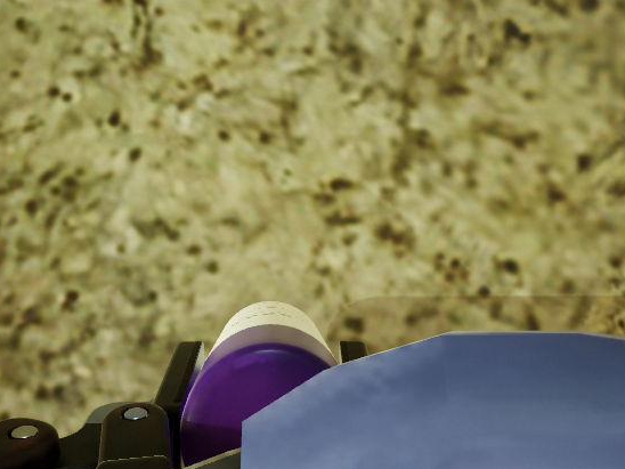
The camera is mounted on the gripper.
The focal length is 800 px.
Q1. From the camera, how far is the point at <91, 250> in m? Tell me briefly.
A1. Estimated at 0.289 m.

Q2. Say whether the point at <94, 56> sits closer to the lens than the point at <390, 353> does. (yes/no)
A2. No

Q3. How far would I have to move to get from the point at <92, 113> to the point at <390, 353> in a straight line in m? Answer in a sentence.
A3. The distance is about 0.268 m.

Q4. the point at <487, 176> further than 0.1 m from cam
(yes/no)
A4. Yes

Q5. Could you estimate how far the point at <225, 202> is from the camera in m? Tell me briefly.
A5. 0.290 m from the camera.

